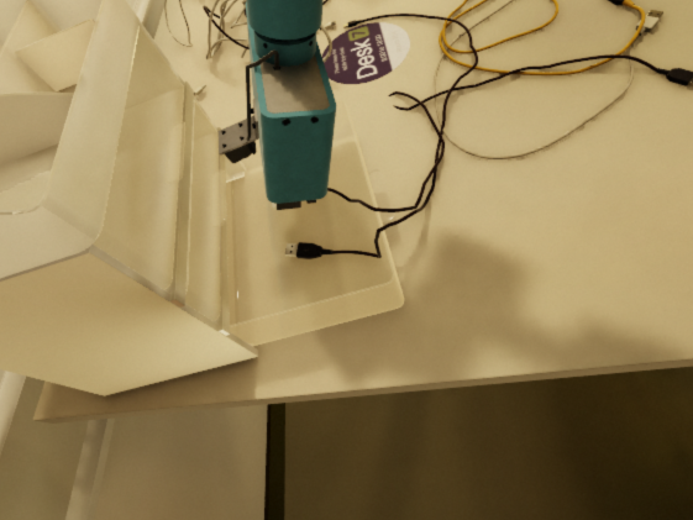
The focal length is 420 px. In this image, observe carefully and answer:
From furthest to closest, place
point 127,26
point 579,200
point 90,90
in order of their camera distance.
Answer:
point 579,200
point 127,26
point 90,90

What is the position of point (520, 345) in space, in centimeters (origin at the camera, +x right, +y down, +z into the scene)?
(13.0, 6.0, 34.9)

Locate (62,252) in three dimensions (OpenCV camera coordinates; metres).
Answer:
(-0.147, -0.006, 0.208)

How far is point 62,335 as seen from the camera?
285 millimetres

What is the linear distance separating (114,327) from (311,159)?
0.179 metres

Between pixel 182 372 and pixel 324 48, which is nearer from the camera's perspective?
pixel 182 372

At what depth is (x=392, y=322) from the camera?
0.380 metres

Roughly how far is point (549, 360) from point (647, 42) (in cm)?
35.4

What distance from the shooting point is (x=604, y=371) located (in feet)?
1.120

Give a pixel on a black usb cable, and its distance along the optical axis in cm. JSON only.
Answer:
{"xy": [681, 78], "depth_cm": 40.4}

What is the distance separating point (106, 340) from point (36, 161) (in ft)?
0.439

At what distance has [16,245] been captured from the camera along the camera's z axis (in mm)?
195

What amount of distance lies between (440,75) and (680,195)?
26.3 cm

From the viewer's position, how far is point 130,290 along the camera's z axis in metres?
0.250

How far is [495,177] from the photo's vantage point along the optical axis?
1.361 ft

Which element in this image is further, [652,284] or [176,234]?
[652,284]

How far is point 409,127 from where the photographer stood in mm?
467

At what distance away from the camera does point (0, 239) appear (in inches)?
7.45
